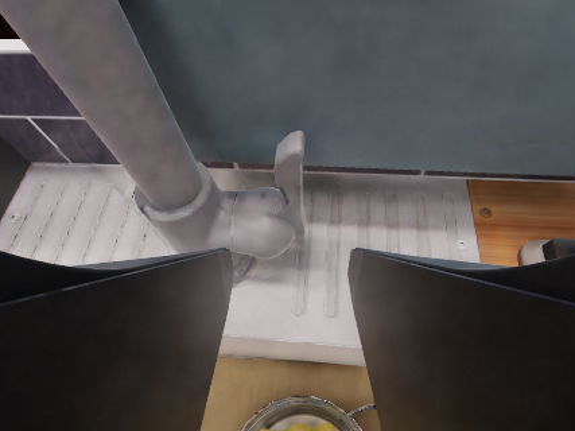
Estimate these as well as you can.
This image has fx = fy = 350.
The scene depth at the tap spout @ <105, 84> is 10cm.
Comparing how far the spot at <449, 89> and the spot at <239, 274> are from the camera, the farther is the spot at <239, 274>.
When the spot at <133, 78> and the spot at <392, 398> are compared by distance to the camera, the closer is the spot at <392, 398>.
From the viewpoint of this photo, the spot at <453, 151> is 16cm away.
Between the spot at <159, 80> and the spot at <552, 43>, the object deeper in the scene is the spot at <159, 80>.
